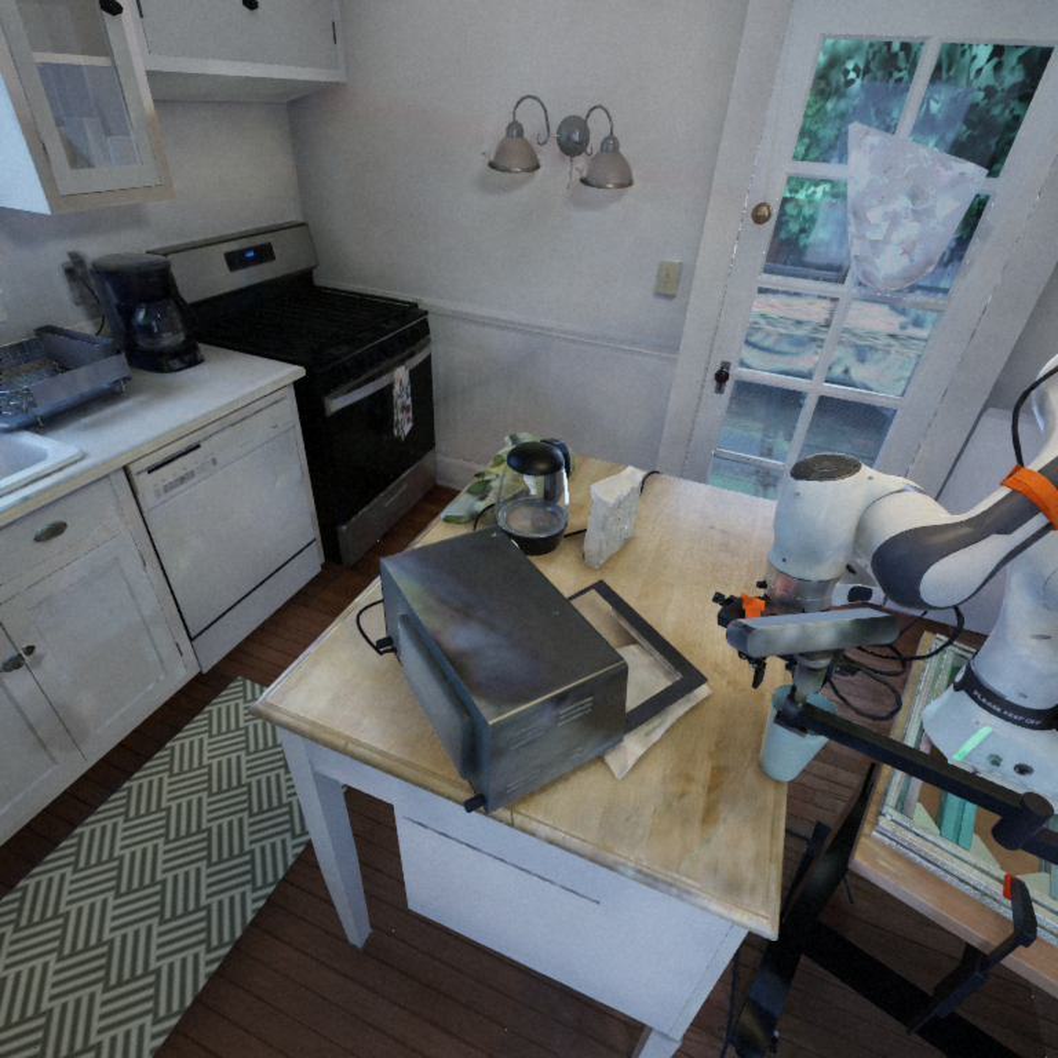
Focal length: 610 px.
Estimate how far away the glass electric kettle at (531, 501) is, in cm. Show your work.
Real size ≈ 23.0 cm
Edges: (530, 552), (534, 441)
Size in the image = √((534 − 530)² + (552 − 441)²) = 111 px
Depth = focal length × real size / size in the image = 610 × 23.0 / 111 = 126.4 cm
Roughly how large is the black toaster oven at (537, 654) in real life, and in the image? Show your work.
Real size ≈ 39.0 cm
Edges: (470, 531), (593, 757)
Size in the image = √((593 − 470)² + (757 − 531)²) = 257 px
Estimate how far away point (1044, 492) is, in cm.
57.1
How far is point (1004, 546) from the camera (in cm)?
59.4
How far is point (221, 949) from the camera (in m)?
1.452
